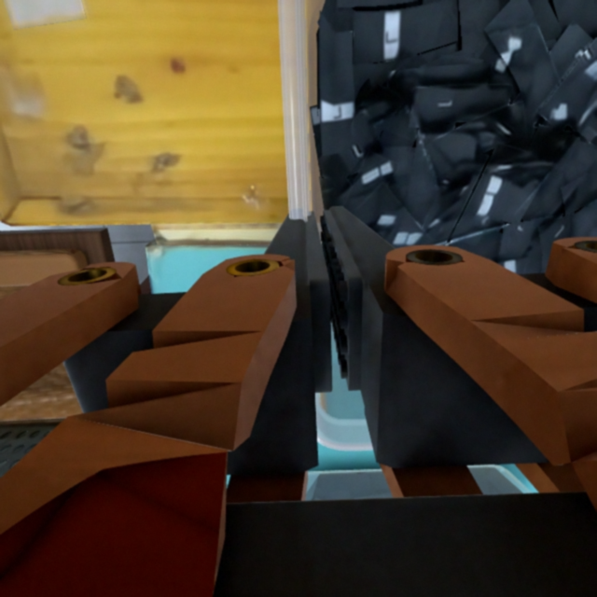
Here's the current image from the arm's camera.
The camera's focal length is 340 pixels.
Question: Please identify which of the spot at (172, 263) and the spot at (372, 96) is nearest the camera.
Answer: The spot at (372, 96)

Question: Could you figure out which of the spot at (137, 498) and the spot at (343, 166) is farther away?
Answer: The spot at (343, 166)

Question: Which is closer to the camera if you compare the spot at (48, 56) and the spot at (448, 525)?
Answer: The spot at (448, 525)

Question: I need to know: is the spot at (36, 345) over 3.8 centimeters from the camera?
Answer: No

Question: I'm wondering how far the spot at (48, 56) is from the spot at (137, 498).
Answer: 16.9 centimeters

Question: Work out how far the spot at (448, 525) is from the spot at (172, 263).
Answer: 16.4 centimeters

